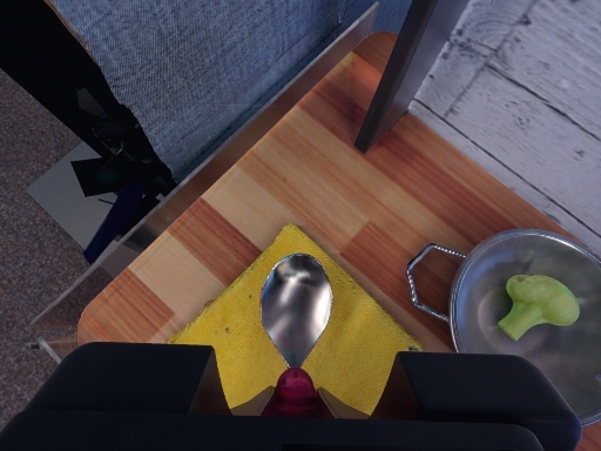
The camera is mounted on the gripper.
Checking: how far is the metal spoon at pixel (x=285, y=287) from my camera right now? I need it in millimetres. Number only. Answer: 161
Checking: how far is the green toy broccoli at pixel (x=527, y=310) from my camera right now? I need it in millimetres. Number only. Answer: 193
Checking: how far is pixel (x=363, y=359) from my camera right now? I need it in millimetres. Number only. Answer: 190
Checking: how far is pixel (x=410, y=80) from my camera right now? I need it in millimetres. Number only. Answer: 180
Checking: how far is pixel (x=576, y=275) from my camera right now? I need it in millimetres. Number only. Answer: 199
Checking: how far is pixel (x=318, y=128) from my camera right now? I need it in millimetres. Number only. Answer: 236
